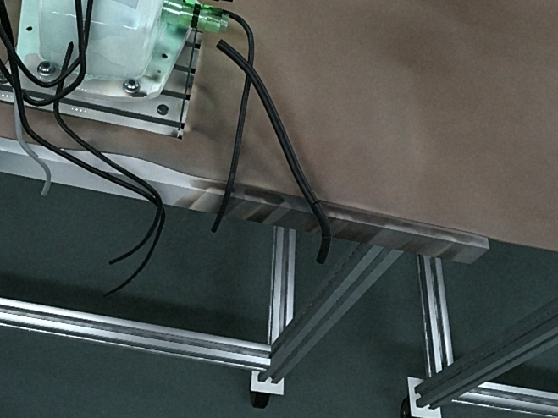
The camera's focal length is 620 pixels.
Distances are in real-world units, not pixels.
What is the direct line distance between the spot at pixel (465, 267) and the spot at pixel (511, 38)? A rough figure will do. 84 cm
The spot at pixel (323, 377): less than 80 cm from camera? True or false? false
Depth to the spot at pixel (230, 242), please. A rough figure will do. 143 cm
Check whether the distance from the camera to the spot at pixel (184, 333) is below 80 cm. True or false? false
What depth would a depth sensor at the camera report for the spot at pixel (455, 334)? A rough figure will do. 147 cm
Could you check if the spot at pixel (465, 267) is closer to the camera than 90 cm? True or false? false
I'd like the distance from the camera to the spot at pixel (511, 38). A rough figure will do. 85 cm
